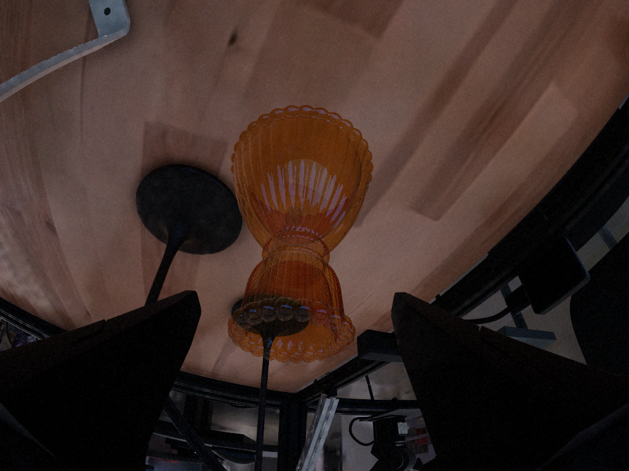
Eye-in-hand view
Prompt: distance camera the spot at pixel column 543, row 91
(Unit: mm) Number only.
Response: 105

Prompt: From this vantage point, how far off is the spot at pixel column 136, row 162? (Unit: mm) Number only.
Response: 140

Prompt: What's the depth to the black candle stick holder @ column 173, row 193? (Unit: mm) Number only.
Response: 144

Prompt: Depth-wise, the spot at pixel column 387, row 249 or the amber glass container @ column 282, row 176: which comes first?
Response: amber glass container @ column 282, row 176

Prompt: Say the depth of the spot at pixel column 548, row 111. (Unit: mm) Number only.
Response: 113

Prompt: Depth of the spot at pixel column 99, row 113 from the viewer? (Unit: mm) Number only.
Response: 116

